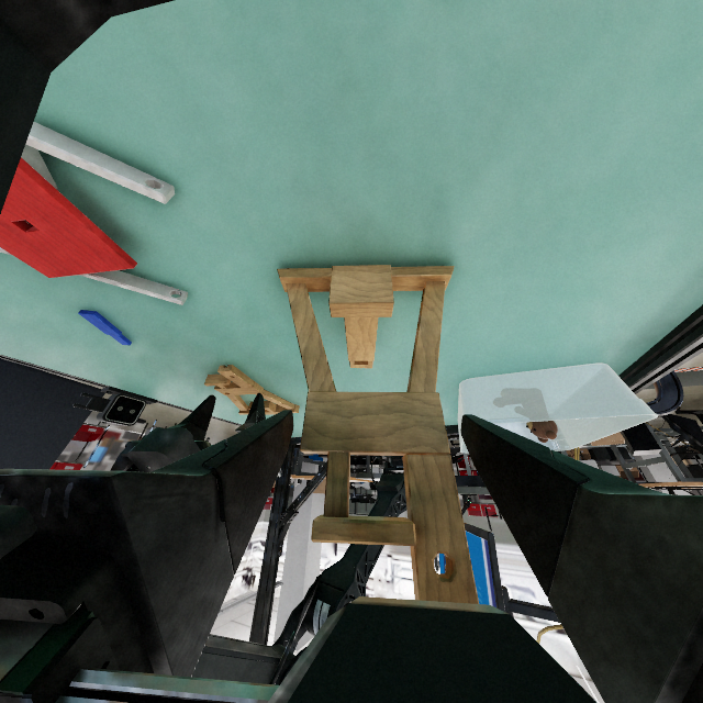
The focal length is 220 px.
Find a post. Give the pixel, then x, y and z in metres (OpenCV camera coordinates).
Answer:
(96, 321), at (-0.251, -0.030, 0.220)

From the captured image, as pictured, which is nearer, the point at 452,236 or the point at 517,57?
the point at 517,57

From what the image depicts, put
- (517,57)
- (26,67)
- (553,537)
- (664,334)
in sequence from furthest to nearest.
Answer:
1. (664,334)
2. (517,57)
3. (553,537)
4. (26,67)

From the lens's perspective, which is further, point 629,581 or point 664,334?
point 664,334

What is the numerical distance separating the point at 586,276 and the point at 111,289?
380 millimetres

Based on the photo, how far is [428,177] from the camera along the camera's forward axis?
11.7 cm

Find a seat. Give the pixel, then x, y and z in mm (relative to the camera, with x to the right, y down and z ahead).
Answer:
(47, 244), at (-183, -65, 135)

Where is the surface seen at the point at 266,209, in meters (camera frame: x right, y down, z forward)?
(-0.050, -0.084, 0.133)

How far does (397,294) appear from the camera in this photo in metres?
0.188

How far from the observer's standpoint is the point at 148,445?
224 mm

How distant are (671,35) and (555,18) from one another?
4.4 cm

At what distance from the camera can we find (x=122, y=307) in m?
0.209

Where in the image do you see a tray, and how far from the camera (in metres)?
(120,171), 0.111 metres

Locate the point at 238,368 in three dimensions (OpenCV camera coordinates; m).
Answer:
(-0.157, 0.024, 0.312)

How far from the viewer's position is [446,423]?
53.2 centimetres

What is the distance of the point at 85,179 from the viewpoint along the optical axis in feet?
0.400

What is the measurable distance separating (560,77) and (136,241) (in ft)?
0.785

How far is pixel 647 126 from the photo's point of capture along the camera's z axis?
0.099 meters

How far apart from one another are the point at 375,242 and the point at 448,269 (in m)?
0.055

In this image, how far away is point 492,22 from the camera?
7.8 cm
